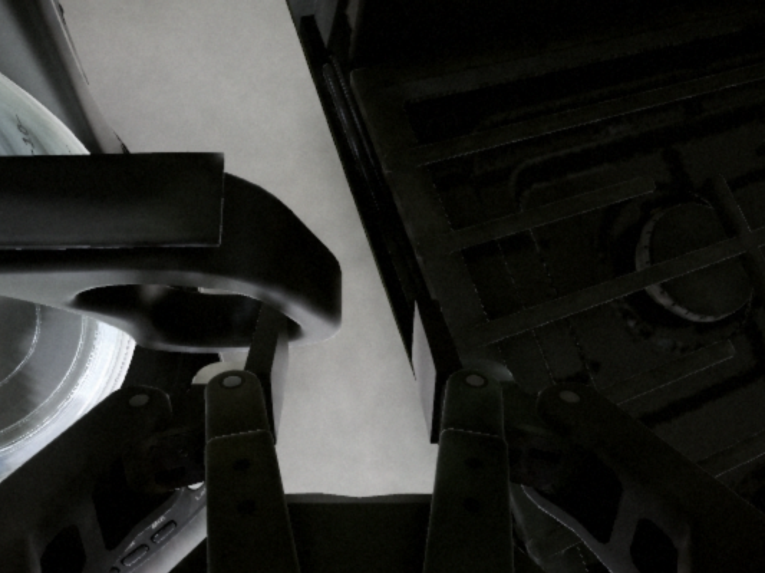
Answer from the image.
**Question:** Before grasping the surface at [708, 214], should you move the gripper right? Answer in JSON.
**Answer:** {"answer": true}

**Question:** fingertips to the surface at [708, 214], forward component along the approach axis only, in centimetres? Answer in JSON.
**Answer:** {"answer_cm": 19.6}

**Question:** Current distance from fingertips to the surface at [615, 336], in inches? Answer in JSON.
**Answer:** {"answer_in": 10.1}

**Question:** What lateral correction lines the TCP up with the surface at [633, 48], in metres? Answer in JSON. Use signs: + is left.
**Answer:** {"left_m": -0.182}

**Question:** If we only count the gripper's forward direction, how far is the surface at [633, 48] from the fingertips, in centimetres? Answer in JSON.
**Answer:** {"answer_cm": 22.9}

